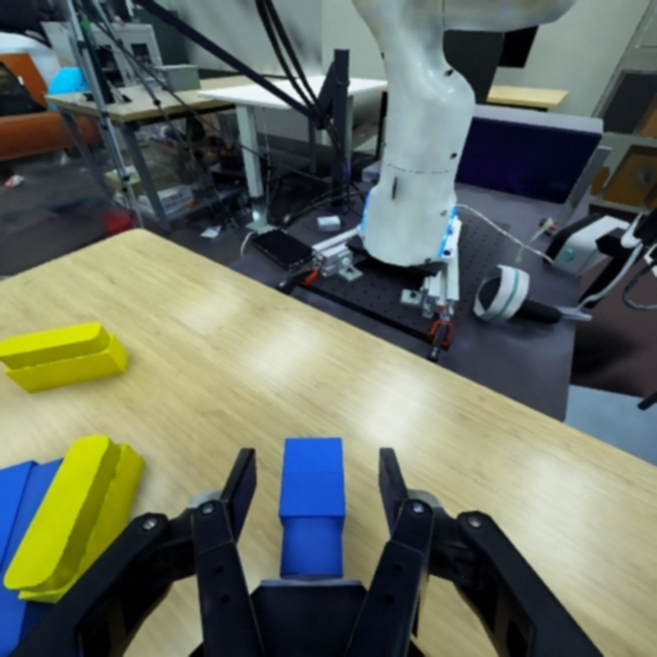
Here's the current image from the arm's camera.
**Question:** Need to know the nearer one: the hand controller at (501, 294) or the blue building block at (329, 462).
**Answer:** the blue building block

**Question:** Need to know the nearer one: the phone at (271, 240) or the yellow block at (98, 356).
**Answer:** the yellow block

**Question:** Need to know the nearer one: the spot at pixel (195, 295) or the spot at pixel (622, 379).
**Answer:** the spot at pixel (195, 295)

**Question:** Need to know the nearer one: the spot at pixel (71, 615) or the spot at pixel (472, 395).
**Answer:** the spot at pixel (71, 615)

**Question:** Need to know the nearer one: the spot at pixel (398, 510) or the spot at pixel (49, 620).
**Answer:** the spot at pixel (49, 620)

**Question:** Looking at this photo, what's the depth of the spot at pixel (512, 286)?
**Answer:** ~43.2 cm

